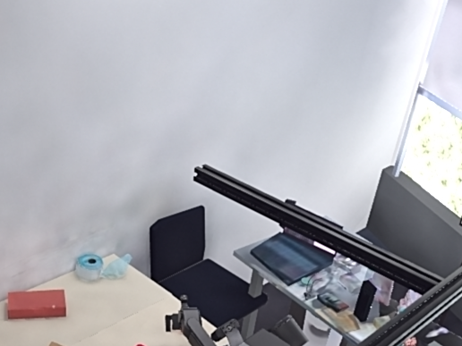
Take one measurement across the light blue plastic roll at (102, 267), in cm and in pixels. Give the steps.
Real size: about 23.1 cm
Endpoints: (76, 267), (128, 267)
Size in pixels = 128 - 76 = 52 px
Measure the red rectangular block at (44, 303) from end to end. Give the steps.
Real size: about 22.9 cm
Endpoints: (8, 305), (65, 303)
Size in pixels = sqrt((65 - 8)^2 + (305 - 303)^2) = 57 px
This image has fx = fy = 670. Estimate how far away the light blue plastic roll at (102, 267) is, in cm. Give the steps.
Depth = focal length * real size / size in pixels = 670 * 23.1 / 52 = 297.6 cm
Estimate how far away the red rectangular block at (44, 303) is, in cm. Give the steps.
Depth = focal length * real size / size in pixels = 670 * 22.9 / 57 = 269.2 cm
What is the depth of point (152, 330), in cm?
279.2
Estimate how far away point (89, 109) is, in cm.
269.6
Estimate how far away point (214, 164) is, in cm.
347.1
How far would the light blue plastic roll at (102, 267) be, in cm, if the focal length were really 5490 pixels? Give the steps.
Depth = focal length * real size / size in pixels = 5490 * 23.1 / 52 = 2438.8 cm
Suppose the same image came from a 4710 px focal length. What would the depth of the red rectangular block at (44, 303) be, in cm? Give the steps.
Depth = focal length * real size / size in pixels = 4710 * 22.9 / 57 = 1892.3 cm
